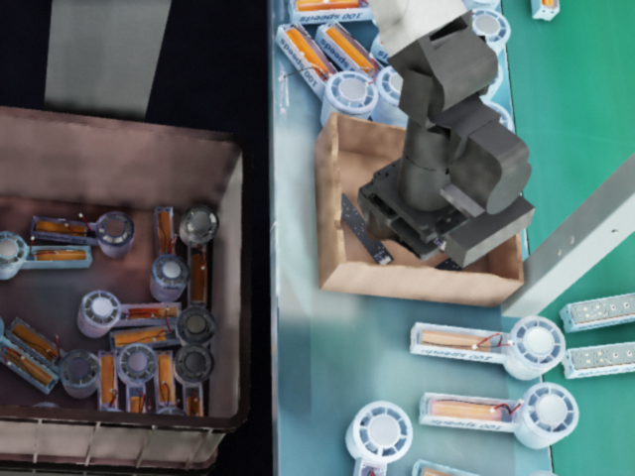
Prompt: The handheld fan at pixel (x=136, y=384) is how far from the camera? Give it in m.
Response: 1.62m or so.

Prompt: From the camera, how far is the surface at (x=215, y=432)? Give it in m.
Response: Its depth is about 1.44m.

Prompt: Would you say the surface at (x=523, y=132) sits under 0.88m away from the camera? (Y/N)
Response: N

Prompt: How far off is the surface at (x=274, y=169) from whoever took this picture? Give it in m.
Response: Maybe 1.25m.

Prompt: hey which is further back, the surface at (x=186, y=85) or the surface at (x=198, y=352)
Response: I think the surface at (x=186, y=85).

Prompt: What depth does the camera see the surface at (x=563, y=267) at? Give it in m.
Response: Somewhere near 1.12m.

Prompt: I'd like the distance from the camera to the surface at (x=451, y=428). Give it in m.
Response: It's roughly 1.17m from the lens.

